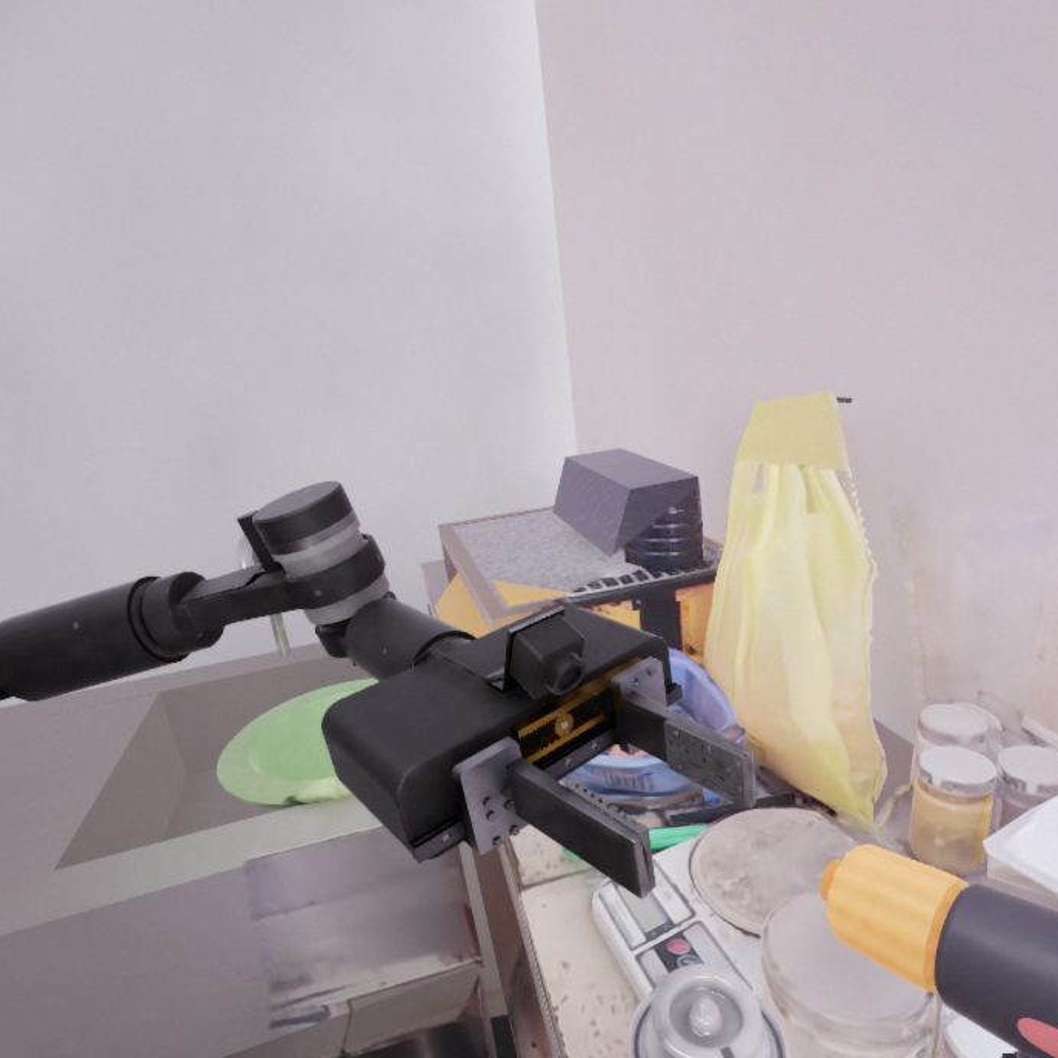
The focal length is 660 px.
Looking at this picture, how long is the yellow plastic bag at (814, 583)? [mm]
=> 394
